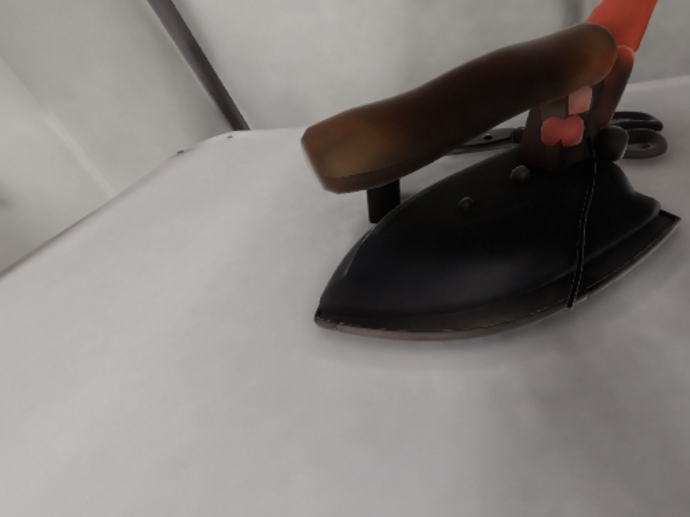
1. Find the depth of the surface at [504, 226].
156 mm.
2. Looking at this photo, is the surface at [501, 276] or the surface at [447, 186] farther from where the picture was taken?
The surface at [447, 186].
3. Q: distance between the black steam iron seen at [469, 235] and the surface at [447, 186]?
47 mm.
4. Which of the black steam iron seen at [469, 235] or the surface at [329, 145] is the shorter distance from the camera?
The surface at [329, 145].
5. At what distance from the camera does the surface at [393, 134] appear?
123 mm.
6. How far into the scene is the surface at [460, 309], counting from the camera?
155 mm.
7. Work out how far the surface at [424, 308] is from the camera's viewpoint.
156 mm.
8. Roughly how far is the surface at [329, 145] from the surface at [460, 309] in the actual scene?
99 mm.
